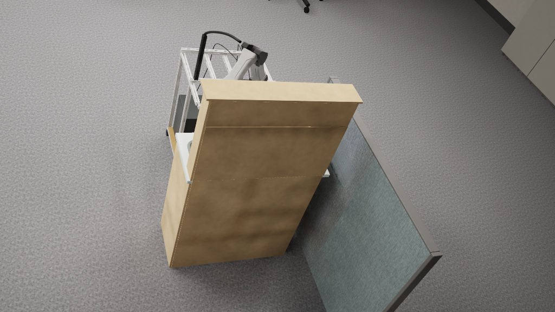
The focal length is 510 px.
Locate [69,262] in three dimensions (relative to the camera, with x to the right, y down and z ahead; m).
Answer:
(-0.965, 0.496, 2.372)

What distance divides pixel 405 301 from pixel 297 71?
2.003 meters

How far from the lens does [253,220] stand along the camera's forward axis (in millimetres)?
2411

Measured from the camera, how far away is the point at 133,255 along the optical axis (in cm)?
249.3

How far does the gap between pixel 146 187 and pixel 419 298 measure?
161.3 centimetres

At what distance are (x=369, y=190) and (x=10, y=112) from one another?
6.849 feet

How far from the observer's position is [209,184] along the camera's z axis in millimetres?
2123

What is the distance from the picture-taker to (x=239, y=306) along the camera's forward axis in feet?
8.057

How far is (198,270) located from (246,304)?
29.2 centimetres

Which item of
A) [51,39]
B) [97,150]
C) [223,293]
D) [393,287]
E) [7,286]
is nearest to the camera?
[393,287]

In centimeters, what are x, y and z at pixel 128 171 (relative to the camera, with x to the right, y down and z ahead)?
(-83.1, 8.6, 285.2)

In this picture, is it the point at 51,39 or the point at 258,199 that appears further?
the point at 51,39

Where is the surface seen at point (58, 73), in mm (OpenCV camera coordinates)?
(-1394, -525, 3257)

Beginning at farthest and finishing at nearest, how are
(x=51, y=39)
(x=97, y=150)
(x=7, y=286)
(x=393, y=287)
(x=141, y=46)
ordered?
(x=141, y=46), (x=51, y=39), (x=97, y=150), (x=7, y=286), (x=393, y=287)

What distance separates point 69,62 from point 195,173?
1809 mm

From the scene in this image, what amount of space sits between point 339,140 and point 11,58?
228.1 cm

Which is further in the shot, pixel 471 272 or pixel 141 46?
pixel 141 46

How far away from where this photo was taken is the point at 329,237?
251.6cm

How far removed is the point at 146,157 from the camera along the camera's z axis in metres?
2.961

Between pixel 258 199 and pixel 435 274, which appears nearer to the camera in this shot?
pixel 258 199

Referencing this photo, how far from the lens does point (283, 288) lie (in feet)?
8.515

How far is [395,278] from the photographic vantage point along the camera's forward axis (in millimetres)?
2033

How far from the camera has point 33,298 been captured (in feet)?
7.253
